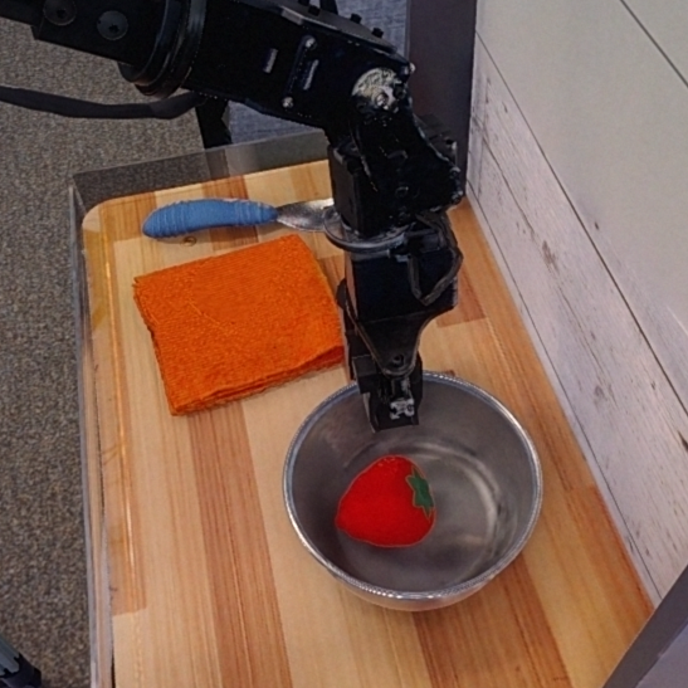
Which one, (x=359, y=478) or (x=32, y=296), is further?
(x=32, y=296)

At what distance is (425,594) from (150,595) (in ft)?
0.45

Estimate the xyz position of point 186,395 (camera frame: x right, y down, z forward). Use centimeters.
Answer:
(-8.4, 2.8, 48.6)

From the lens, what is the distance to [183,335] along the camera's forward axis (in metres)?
0.51

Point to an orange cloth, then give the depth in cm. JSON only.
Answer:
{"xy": [286, 327], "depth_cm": 51.0}

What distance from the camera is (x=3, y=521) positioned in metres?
1.05

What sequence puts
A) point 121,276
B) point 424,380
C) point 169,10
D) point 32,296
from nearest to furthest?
point 169,10 → point 424,380 → point 121,276 → point 32,296

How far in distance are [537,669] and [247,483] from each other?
16.7cm

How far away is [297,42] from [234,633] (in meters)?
0.26

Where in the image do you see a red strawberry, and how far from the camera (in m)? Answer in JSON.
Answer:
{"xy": [382, 501], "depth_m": 0.402}

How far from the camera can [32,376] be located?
1178mm

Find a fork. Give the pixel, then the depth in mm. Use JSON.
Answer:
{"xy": [230, 211], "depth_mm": 560}

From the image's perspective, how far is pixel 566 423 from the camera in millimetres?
469

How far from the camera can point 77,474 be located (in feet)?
3.55

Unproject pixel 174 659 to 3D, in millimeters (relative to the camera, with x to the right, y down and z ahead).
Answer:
(-76, 141, 406)

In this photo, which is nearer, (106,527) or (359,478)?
(359,478)

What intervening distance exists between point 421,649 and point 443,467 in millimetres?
94

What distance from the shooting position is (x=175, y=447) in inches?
18.73

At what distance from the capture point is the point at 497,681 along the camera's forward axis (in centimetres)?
39.0

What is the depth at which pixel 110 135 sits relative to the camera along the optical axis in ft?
4.83
